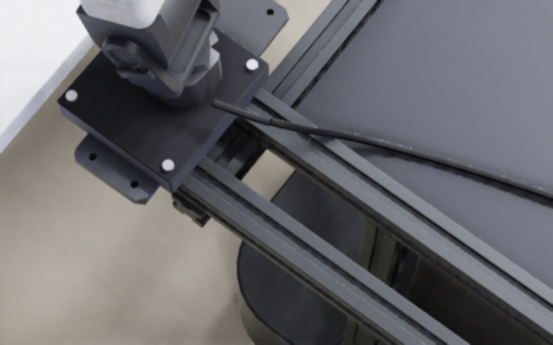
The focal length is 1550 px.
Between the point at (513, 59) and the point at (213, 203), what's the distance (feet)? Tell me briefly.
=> Around 0.9 feet.
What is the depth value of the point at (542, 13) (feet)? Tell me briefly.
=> The point at (542, 13) sits about 4.1 feet away.
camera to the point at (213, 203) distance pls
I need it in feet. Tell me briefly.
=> I'd estimate 3.9 feet.
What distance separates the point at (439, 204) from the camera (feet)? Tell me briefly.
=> Roughly 4.0 feet from the viewpoint.
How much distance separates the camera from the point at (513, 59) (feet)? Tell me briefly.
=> Roughly 4.1 feet from the viewpoint.
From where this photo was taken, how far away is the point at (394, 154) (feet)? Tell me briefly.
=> Close to 4.0 feet.
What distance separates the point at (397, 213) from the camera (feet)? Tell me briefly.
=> 3.9 feet from the camera.
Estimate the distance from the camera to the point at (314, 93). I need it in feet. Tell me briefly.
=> Estimated at 4.1 feet.
